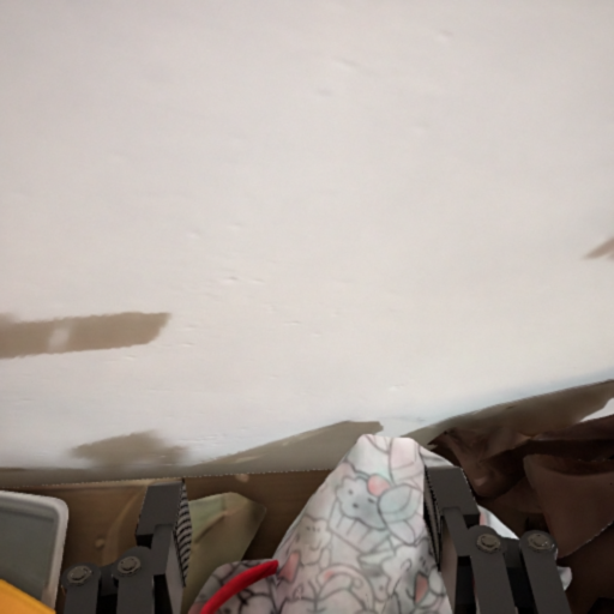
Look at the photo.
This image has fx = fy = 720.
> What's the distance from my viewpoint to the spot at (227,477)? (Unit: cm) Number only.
39.6
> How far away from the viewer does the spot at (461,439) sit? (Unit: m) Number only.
0.416
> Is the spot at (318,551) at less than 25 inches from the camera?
yep
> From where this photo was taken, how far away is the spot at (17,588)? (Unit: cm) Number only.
30.2
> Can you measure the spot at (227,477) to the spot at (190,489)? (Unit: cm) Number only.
2.3
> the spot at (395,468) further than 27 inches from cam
nope
